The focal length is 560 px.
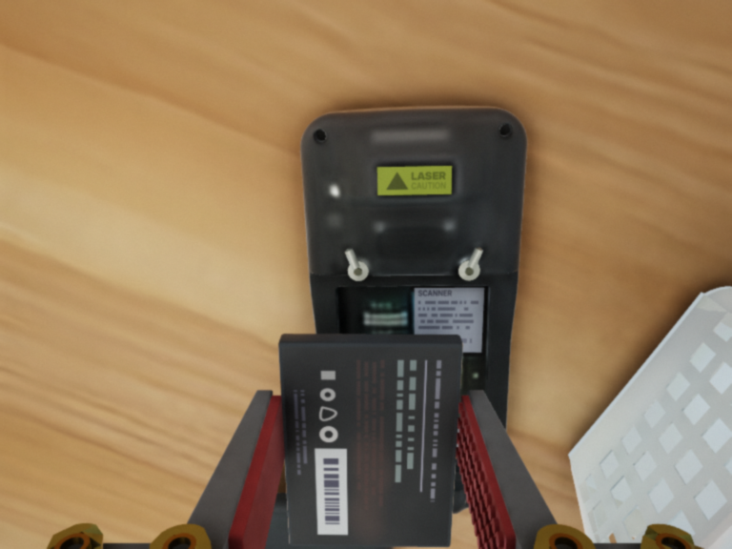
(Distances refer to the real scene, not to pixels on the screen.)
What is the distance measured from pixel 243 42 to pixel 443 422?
0.457 ft

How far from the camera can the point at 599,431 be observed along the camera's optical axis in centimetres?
21.7

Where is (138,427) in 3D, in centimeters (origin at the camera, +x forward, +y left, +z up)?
(24.2, 9.8, -6.6)

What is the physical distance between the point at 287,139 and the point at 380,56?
0.140ft

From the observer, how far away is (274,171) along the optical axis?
201 mm

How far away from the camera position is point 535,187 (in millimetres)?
196

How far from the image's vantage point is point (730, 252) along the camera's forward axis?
0.199 meters

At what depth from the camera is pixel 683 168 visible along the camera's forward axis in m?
0.191

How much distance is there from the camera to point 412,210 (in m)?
0.174

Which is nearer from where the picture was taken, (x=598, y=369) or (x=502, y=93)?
(x=502, y=93)

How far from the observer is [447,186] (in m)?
0.167

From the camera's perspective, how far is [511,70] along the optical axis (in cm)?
18.4

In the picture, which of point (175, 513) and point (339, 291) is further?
point (175, 513)

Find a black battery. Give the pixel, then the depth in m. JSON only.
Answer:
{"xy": [362, 388], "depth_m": 0.161}

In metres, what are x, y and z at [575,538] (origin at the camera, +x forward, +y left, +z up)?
(0.104, -0.039, -0.049)

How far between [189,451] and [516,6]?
0.216 metres

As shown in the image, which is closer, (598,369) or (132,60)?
(132,60)

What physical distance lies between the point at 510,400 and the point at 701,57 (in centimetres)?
13.8
